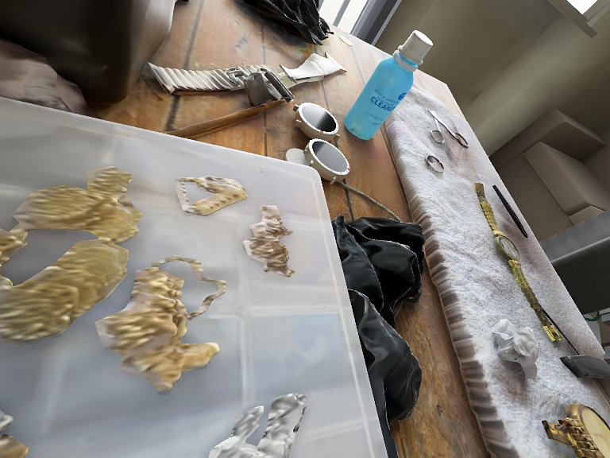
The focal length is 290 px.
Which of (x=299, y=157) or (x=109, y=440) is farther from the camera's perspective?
(x=299, y=157)

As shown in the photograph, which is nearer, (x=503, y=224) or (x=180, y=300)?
(x=180, y=300)

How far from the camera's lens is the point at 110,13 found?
0.496 feet

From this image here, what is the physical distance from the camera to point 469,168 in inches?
14.69

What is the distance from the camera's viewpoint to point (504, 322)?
0.739 feet

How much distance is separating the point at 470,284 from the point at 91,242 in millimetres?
259

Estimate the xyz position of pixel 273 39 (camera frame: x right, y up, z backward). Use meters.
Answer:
(-0.040, 0.242, -0.367)

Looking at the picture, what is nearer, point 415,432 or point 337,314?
point 337,314

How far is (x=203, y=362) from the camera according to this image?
0.103 m

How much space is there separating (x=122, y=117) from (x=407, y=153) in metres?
0.270

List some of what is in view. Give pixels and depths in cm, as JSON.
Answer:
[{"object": "clear organiser box", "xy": [264, 344], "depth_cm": 11.7}, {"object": "silver jewellery", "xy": [283, 429], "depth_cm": 10.3}, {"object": "gold jewelry", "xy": [24, 304], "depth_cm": 9.0}, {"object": "crumpled white scrap", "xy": [523, 345], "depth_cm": 19.2}]

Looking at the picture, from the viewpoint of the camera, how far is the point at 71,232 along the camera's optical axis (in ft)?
0.354

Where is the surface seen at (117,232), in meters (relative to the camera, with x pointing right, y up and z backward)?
(-0.075, -0.001, -0.114)

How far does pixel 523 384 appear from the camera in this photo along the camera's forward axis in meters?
0.202

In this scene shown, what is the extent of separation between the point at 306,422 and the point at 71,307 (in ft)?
0.301

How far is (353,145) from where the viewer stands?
1.033 ft

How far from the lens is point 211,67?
0.909 feet

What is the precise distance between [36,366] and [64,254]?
3.7 cm
